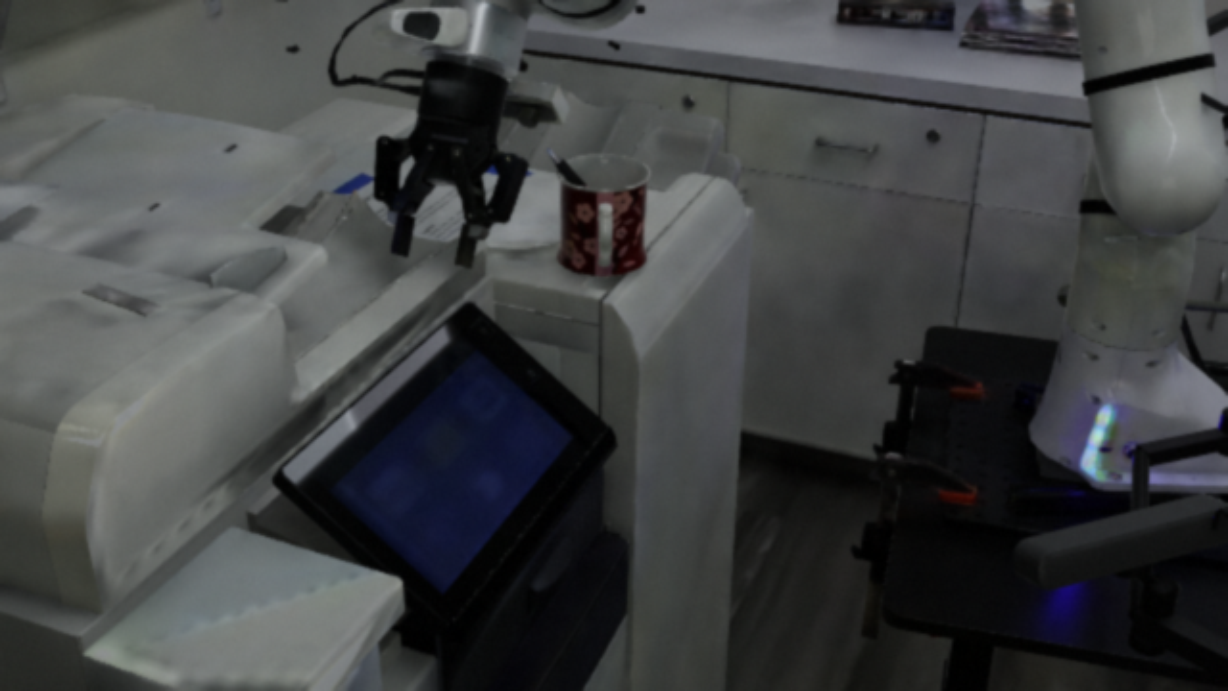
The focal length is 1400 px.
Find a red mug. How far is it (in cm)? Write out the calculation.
Pixel: (616, 248)
Opposite edges: (560, 214), (646, 214)
Span in pixels = 646 - 560 = 86 px
Real span: about 8.4 cm
Depth = focal length * real span / span in pixels = 1400 * 8.4 / 86 = 136.7 cm
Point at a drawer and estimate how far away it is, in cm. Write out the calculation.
Pixel: (902, 154)
Opposite edges: (727, 123), (978, 159)
Span in pixels = sqrt((978 - 727)^2 + (159 - 123)^2) = 254 px
Real span: about 44.4 cm
Depth = focal length * real span / span in pixels = 1400 * 44.4 / 254 = 244.7 cm
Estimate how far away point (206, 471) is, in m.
0.968
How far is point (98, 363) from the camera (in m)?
0.923
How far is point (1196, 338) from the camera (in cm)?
234.8
